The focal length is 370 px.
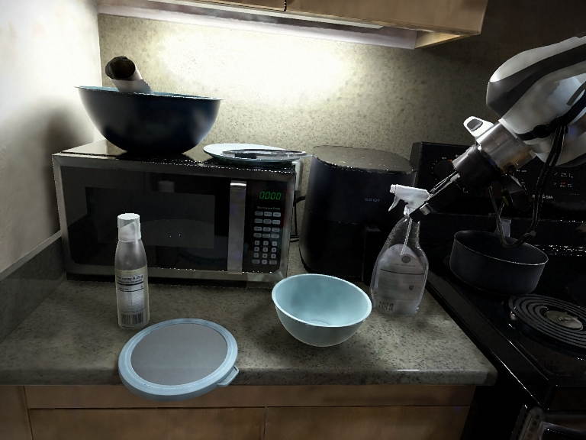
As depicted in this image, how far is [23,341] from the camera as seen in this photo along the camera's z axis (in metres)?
0.609

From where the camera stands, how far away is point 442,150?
101.3 cm

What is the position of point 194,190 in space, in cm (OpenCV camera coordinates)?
(-19.9, -6.0, 74.2)

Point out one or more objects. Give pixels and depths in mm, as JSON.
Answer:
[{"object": "lid", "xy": [204, 358], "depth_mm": 593}, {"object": "clear spray bottle", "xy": [396, 257], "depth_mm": 756}, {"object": "large dark blue bowl", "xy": [116, 117], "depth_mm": 676}, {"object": "slim bottle", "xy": [132, 299], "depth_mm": 642}, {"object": "black saucepan", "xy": [481, 262], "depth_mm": 778}]

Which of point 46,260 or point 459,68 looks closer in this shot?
point 46,260

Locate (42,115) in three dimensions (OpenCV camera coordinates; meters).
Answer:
(-0.490, -0.204, 0.715)

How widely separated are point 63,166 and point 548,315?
0.998 metres

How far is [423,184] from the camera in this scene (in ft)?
3.323

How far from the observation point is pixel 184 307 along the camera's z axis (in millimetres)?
747

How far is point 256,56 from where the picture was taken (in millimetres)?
999

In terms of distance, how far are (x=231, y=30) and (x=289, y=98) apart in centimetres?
22.9

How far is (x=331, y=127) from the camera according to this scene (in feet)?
3.545

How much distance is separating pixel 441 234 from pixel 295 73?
2.059ft

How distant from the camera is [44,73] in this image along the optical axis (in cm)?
71.5

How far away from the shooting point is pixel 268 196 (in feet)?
2.489

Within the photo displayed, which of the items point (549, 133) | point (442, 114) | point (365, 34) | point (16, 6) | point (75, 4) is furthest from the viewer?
point (442, 114)

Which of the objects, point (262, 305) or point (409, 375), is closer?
point (409, 375)

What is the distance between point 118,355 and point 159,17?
2.708 feet
